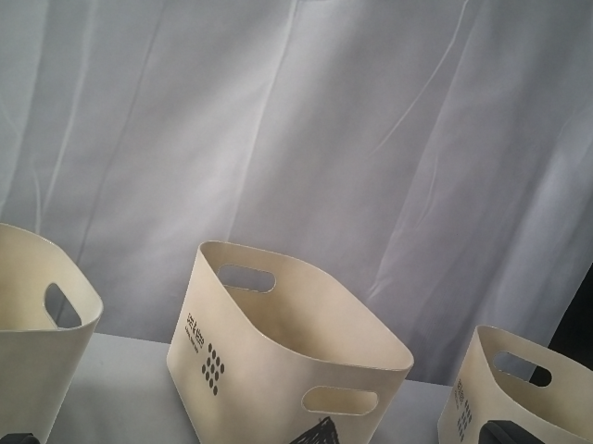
### Please tell me the depth of the cream bin near (326, 353) as seen from the camera. Answer in centimeters. A rough figure will do.
72

### Please tell me the depth of the spot at pixel (82, 396) as seen from the camera. Answer in centimeters. A rough figure will do.
60

### Please tell me the depth of the spot at pixel (339, 103) as seen from the camera. Answer in centimeters. A rough figure will do.
81

### Please tell me the depth of the spot at pixel (120, 136) as seen from the camera. Answer in centimeters. A rough figure will do.
73

